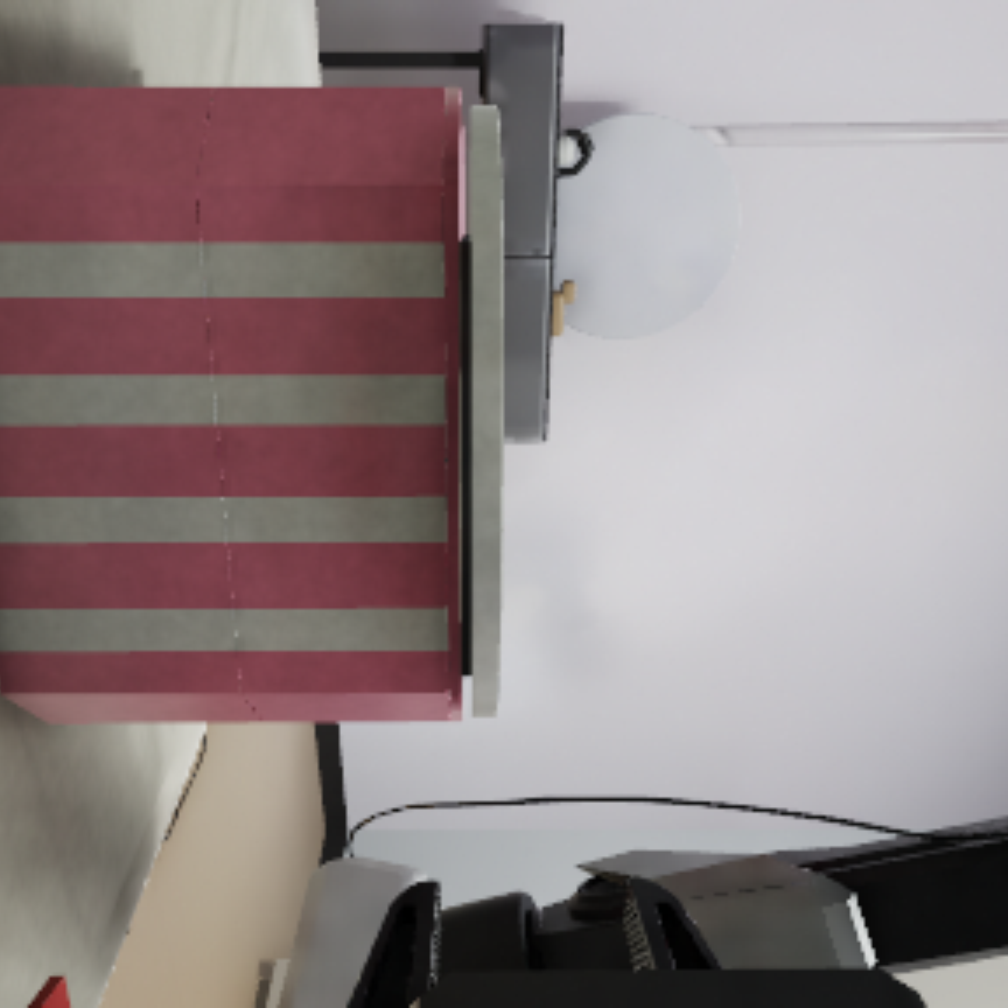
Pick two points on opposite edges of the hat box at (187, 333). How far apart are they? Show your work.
Physical size ≈ 18.9 cm
Edge pixels: (187, 88), (187, 724)
Apparent size = 724 - 88 = 636 px
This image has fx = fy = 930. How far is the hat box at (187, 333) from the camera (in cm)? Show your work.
Distance = focal length × physical size / apparent size = 930 × 18.9 / 636 = 27.6 cm
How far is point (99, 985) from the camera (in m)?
0.364
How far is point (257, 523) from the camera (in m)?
0.268
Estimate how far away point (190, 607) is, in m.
0.276
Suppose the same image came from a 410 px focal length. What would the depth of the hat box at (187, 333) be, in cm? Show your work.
Distance = focal length × physical size / apparent size = 410 × 18.9 / 636 = 12.2 cm
